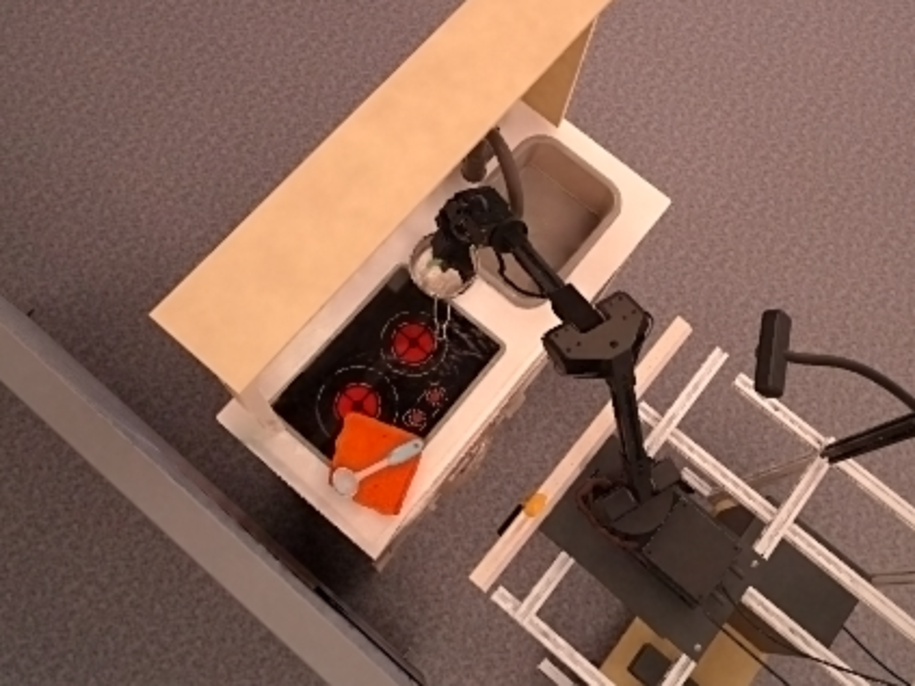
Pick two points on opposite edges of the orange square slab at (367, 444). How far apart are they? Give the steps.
Actual span ~ 7.5 cm
Endpoints: (352, 411), (376, 462)
Apparent span = sqrt((376 - 352)**2 + (462 - 411)**2) = 56 px
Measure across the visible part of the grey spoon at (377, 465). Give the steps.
Actual span ~ 12.8 cm
Endpoints: (333, 488), (422, 443)
Apparent span = sqrt((422 - 333)**2 + (488 - 443)**2) = 100 px
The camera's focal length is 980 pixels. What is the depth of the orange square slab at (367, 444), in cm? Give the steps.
Depth = focal length * actual span / apparent span = 980 * 7.5 / 56 = 131.2 cm
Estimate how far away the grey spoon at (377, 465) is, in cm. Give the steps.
Depth = focal length * actual span / apparent span = 980 * 12.8 / 100 = 125.4 cm
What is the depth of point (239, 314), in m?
0.903
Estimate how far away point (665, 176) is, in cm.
218.0
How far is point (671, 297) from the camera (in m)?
2.084
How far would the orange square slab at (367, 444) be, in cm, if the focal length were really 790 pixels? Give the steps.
Depth = focal length * actual span / apparent span = 790 * 7.5 / 56 = 105.8 cm
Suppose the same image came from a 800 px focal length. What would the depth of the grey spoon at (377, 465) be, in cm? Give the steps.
Depth = focal length * actual span / apparent span = 800 * 12.8 / 100 = 102.4 cm
